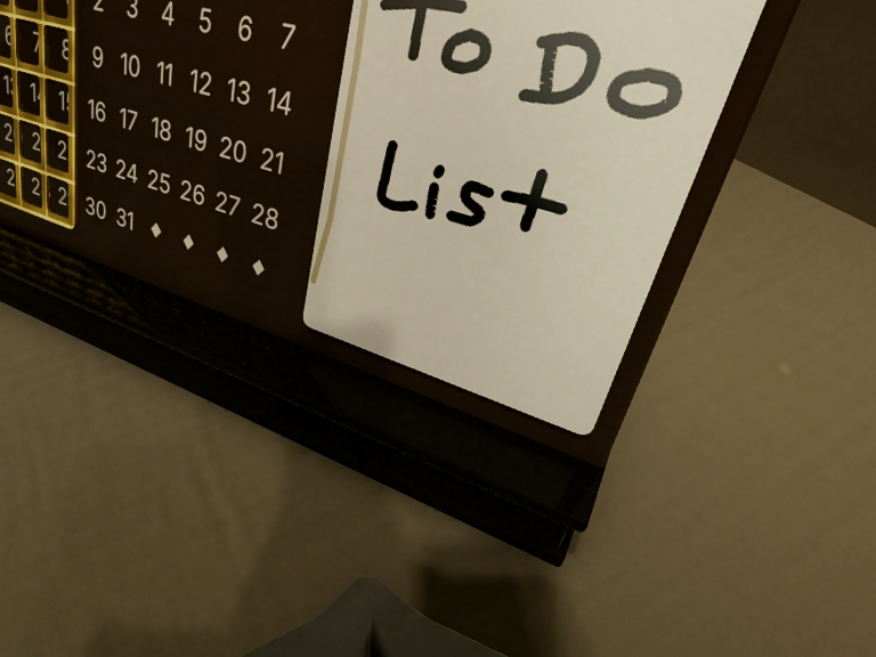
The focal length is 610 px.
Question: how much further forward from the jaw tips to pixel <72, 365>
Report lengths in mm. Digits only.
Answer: 82

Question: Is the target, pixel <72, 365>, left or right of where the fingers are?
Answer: left

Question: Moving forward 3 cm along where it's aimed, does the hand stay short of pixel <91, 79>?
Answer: yes

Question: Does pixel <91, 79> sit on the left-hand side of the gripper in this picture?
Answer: yes

